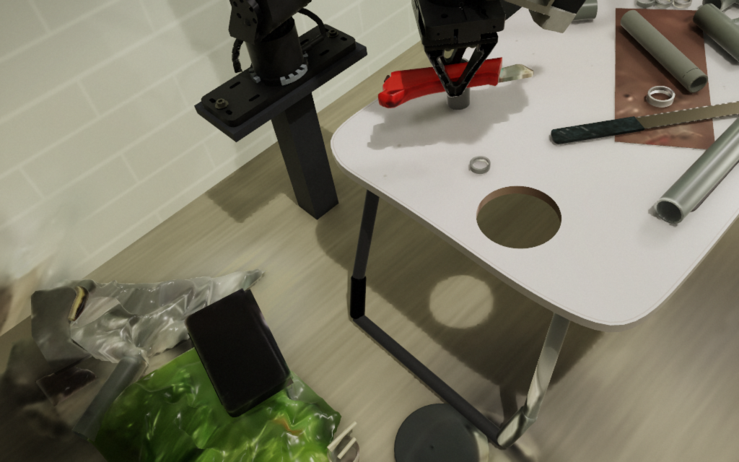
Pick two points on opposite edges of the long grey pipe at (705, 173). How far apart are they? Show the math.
Actual size ~ 2.7 cm
Endpoints: (694, 162), (716, 184)
Apparent size = sqrt((716 - 694)**2 + (184 - 162)**2) = 31 px
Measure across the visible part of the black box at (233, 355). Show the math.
Actual size ~ 8.6 cm
Endpoints: (205, 369), (273, 336)
Apparent size = sqrt((273 - 205)**2 + (369 - 336)**2) = 76 px
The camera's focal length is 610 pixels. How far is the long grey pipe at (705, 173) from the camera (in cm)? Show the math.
Distance from the camera = focal length * actual size / apparent size = 610 * 2.7 / 31 = 53.1 cm
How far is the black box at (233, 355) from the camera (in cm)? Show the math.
Distance from the camera = focal length * actual size / apparent size = 610 * 8.6 / 76 = 69.0 cm
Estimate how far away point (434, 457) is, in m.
0.67
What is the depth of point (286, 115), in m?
0.77
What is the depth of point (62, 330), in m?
0.81
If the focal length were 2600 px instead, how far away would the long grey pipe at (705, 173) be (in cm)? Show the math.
Distance from the camera = focal length * actual size / apparent size = 2600 * 2.7 / 31 = 226.5 cm
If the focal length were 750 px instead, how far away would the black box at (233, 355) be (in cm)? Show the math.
Distance from the camera = focal length * actual size / apparent size = 750 * 8.6 / 76 = 84.9 cm
